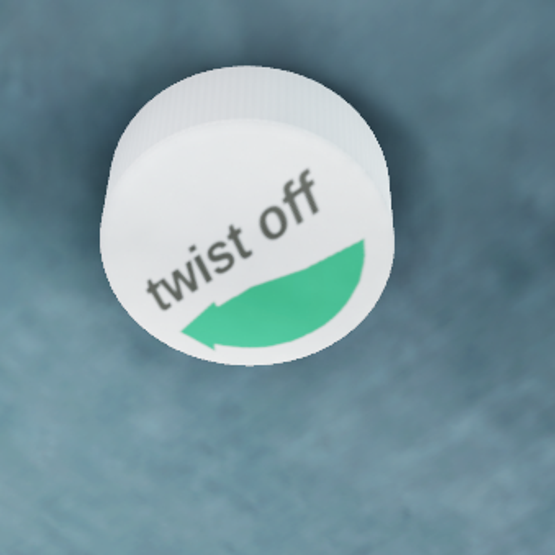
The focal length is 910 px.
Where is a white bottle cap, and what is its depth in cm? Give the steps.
Location: (262, 246)
Opposite edges: (247, 65), (247, 365)
Apparent size = 365 - 65 = 300 px
Physical size ≈ 3.4 cm
Depth = focal length * physical size / apparent size = 910 * 3.4 / 300 = 10.3 cm
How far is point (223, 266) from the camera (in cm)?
9.9
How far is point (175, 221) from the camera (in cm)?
9.5
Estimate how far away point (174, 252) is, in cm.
9.8
